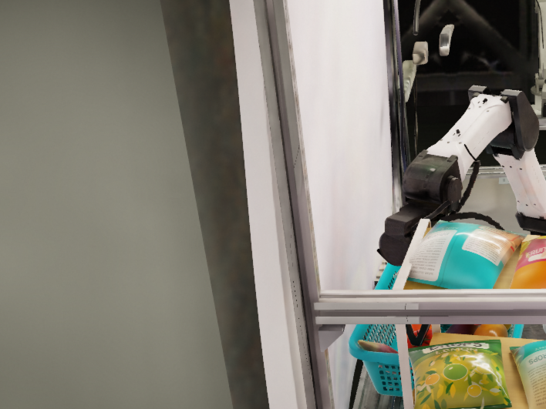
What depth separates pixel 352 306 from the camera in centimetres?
108.8

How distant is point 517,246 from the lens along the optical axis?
1.256 m

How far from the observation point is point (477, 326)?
1677mm

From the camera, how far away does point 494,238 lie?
123.9cm

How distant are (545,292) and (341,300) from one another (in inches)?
9.01

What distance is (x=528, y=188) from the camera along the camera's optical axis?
1716mm

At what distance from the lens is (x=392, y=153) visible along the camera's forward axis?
2.091 metres

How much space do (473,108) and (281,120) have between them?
0.628 metres

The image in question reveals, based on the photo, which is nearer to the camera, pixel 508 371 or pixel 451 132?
pixel 508 371

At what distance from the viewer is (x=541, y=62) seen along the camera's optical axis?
2389mm

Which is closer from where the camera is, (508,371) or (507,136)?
(508,371)

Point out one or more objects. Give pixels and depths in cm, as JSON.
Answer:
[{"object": "green snack bag", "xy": [435, 374], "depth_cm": 127.5}]

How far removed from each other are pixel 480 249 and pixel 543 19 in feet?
4.435

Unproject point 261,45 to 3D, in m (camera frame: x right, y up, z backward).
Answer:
(-0.011, 0.160, -0.980)

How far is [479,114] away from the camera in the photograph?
154.1cm

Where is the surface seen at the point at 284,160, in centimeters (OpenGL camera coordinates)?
(1.3, 4.7, -103.7)

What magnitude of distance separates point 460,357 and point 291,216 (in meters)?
0.383
